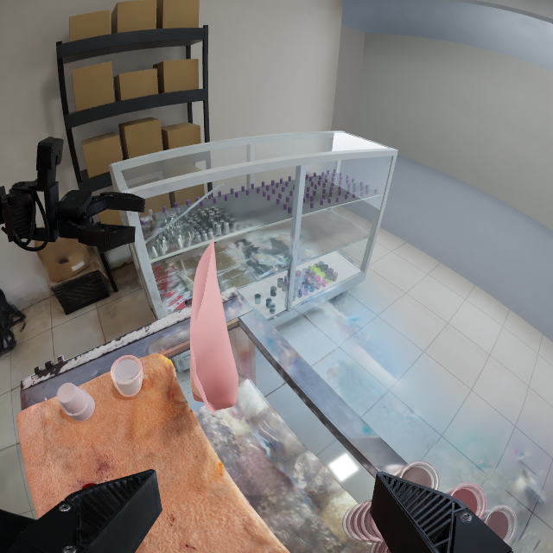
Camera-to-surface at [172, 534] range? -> 20.5 cm or so.
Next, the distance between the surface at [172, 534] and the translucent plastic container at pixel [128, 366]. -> Best guess: 22.4 cm.
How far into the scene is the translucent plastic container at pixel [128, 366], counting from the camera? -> That's 33.1 cm.
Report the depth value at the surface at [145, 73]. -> Close to 125.5 cm.
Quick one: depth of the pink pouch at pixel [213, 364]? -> 26.6 cm or so.
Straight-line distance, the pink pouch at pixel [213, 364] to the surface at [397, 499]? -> Somewhere around 21.7 cm.
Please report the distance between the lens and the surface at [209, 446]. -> About 29.8 cm.
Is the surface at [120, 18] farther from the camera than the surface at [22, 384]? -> yes
